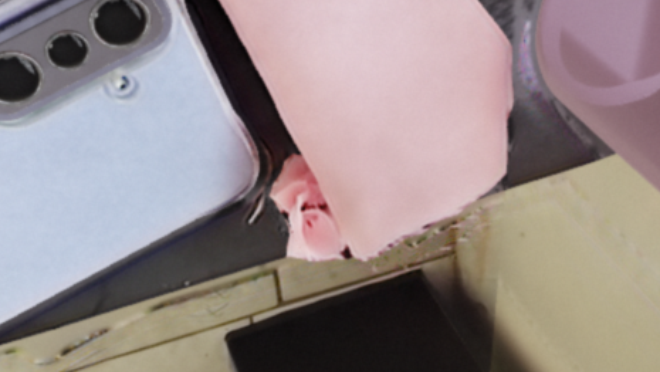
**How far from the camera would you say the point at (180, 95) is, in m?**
0.242 m.

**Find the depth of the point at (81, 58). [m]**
0.223 m.

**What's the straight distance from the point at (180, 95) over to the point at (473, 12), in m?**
0.080 m.

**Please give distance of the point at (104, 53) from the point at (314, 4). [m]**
0.053 m.

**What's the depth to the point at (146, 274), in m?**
0.290 m.

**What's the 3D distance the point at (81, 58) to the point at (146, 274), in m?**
0.090 m.

